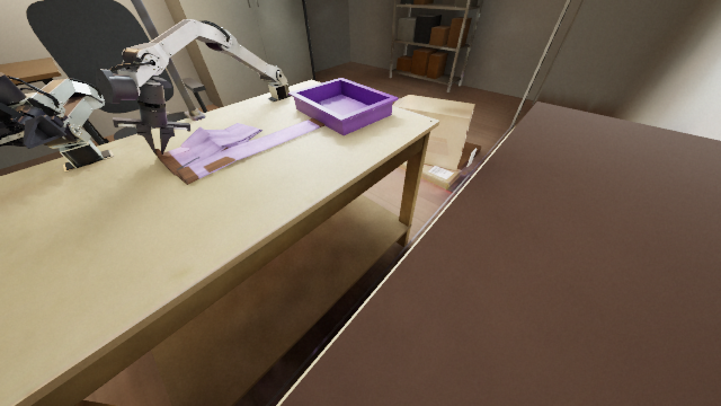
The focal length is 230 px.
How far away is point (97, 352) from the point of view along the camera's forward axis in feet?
1.169

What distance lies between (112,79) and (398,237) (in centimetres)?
112.6

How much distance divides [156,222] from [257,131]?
43.4 centimetres

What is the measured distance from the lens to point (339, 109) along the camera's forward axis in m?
0.968

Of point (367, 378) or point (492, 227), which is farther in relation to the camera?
point (492, 227)

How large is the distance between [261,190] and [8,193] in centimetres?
67.6

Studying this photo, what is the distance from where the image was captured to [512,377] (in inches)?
37.33

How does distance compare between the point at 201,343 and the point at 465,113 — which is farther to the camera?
the point at 465,113

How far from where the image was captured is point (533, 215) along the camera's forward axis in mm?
1574

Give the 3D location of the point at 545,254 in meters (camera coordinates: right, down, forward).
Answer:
(1.072, 0.296, 1.358)

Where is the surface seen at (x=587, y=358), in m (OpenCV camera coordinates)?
(0.957, 0.653, 0.991)

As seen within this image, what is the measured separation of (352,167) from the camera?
2.239 feet

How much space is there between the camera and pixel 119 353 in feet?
1.330

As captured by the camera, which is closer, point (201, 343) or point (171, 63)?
point (171, 63)

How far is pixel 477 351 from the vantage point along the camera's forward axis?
1.015m

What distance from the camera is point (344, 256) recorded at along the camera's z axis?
45.03 inches

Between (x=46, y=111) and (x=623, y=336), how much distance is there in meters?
2.194
